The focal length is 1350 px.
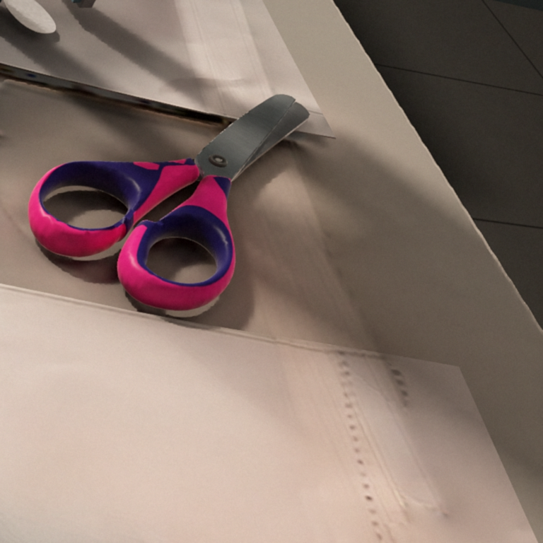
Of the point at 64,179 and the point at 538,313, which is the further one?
the point at 538,313

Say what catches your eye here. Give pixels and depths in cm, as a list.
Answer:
- pink handled scissors (189, 219): 35.7 cm

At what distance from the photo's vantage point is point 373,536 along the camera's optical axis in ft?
0.97

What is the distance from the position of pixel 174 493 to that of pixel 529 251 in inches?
76.52

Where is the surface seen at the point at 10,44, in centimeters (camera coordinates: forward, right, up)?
(40.5, -7.8, 6.8)

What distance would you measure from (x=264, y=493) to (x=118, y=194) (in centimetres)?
10.5

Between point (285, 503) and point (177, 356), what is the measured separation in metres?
0.05

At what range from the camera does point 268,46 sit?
18.53 inches

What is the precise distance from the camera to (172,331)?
0.33 metres

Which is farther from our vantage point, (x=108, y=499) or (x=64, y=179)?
(x=64, y=179)

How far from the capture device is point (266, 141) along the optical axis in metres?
0.41

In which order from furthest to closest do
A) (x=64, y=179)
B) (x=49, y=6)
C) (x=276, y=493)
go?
1. (x=49, y=6)
2. (x=64, y=179)
3. (x=276, y=493)

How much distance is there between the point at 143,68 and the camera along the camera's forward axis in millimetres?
426

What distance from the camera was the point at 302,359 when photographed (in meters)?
0.34

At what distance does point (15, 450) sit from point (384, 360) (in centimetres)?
11.0

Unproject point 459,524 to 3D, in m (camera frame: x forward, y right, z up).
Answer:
(0.310, 0.043, -0.058)

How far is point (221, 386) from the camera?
319mm

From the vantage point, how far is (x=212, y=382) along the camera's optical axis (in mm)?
319
